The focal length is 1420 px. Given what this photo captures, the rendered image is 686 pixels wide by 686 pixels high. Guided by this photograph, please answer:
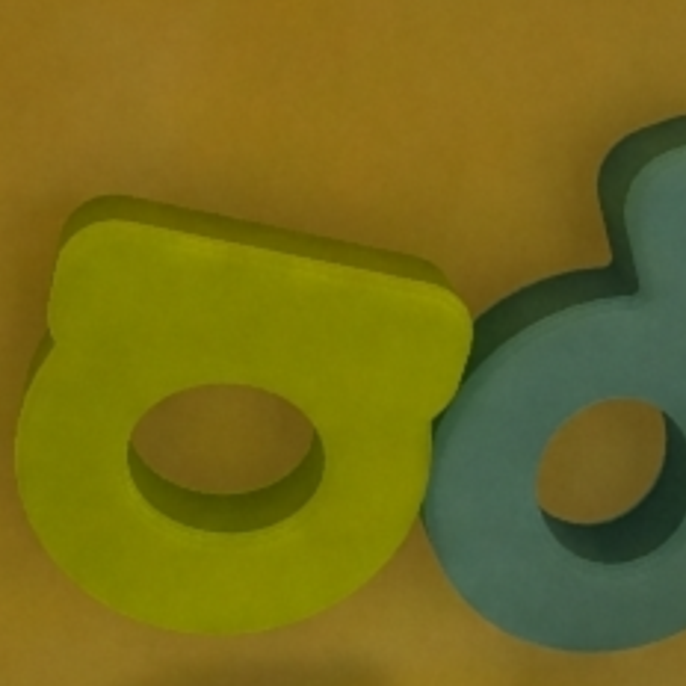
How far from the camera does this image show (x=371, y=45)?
0.079 m

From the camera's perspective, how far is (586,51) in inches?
3.18

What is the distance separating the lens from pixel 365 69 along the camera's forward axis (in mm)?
79

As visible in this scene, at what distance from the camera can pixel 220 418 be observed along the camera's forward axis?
86 millimetres

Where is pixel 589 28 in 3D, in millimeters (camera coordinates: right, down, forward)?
(14, -18, 80)

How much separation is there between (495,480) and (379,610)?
0.016m

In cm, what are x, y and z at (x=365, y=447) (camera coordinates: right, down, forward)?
(0.1, 0.6, 8.0)

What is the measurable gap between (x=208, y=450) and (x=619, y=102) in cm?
3.2

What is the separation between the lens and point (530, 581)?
0.281ft

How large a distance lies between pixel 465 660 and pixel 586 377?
25mm

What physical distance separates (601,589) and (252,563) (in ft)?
0.070

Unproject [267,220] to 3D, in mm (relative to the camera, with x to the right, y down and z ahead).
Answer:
(-4, -7, 82)

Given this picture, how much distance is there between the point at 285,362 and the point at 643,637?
0.030 metres

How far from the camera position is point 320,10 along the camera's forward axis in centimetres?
7.8

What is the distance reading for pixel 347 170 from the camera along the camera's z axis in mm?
81

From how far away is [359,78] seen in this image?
0.261 feet

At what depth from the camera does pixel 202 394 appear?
85mm
